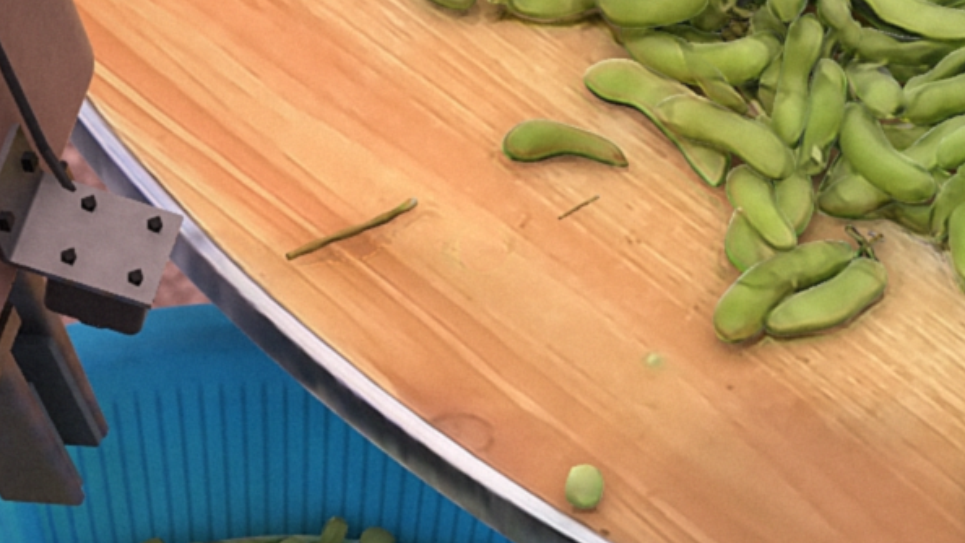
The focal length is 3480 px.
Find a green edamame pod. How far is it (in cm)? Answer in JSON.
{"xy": [743, 142], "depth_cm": 103.8}
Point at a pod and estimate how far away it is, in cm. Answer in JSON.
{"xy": [666, 4], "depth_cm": 106.0}
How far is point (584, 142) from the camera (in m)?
1.044
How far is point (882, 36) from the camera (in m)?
1.063
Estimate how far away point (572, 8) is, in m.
1.076
